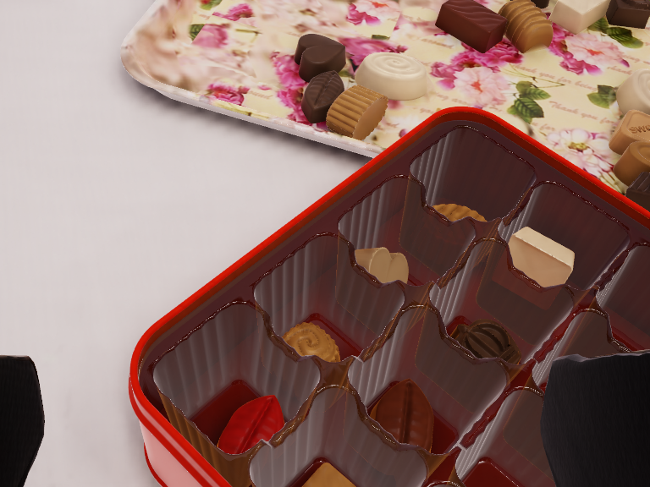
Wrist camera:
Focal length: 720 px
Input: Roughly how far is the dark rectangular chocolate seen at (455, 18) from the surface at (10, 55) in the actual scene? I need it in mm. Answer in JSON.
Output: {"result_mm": 244}
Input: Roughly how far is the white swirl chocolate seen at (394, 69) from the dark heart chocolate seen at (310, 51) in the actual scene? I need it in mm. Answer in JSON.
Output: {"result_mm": 45}
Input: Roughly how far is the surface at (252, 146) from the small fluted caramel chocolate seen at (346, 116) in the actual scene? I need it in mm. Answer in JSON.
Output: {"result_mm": 49}
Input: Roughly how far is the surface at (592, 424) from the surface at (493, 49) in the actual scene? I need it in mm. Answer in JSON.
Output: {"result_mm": 371}
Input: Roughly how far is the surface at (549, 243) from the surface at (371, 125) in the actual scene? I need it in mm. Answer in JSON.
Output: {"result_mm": 112}
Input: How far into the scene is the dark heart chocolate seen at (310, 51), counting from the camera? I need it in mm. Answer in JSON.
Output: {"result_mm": 376}
